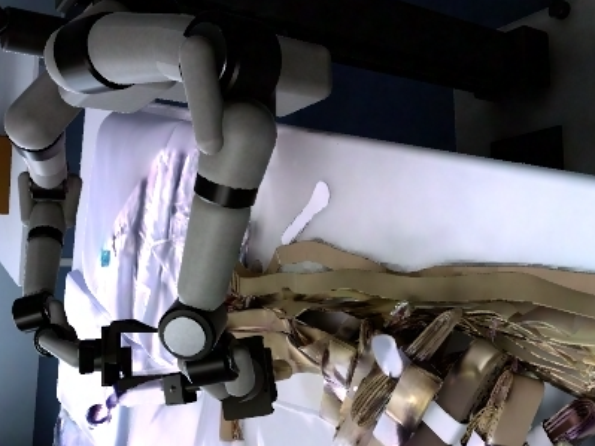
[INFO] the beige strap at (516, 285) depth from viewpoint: 2.7 feet
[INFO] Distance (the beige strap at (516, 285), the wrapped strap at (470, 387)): 0.5 feet
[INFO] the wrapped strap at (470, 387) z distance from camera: 2.5 feet
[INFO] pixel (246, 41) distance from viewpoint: 2.1 feet
